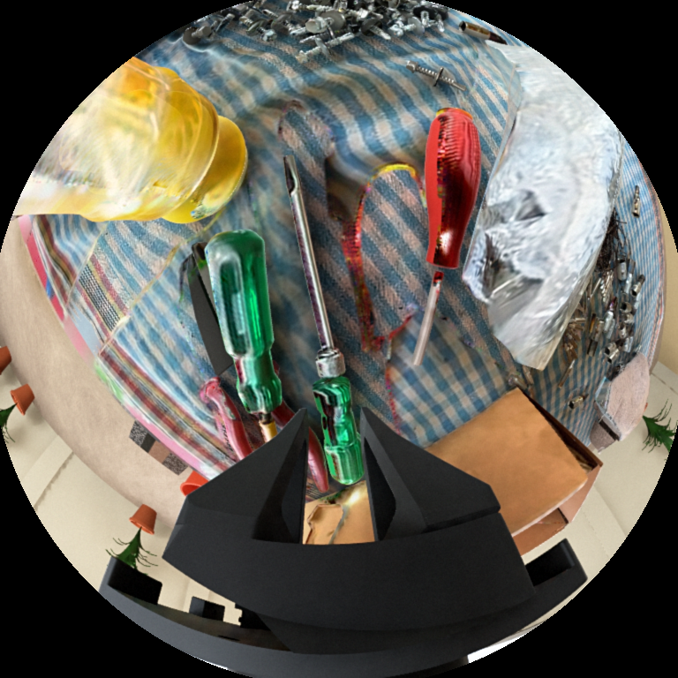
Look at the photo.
Query: What depth would a depth sensor at the camera report for the spot at pixel (355, 290) in mm?
Result: 111 mm.
Query: which one closer to camera, the green screwdriver at (342, 448) or the spot at pixel (299, 157)?
Result: The spot at pixel (299, 157).
Query: Camera distance of the spot at pixel (202, 361) in mm?
Result: 123 mm.
Query: the depth at the spot at pixel (418, 249) in mm?
Result: 103 mm.
Query: Measure how far the green screwdriver at (342, 448) and the spot at pixel (484, 112) are from each other. (Unit: mm)
Result: 203 mm.
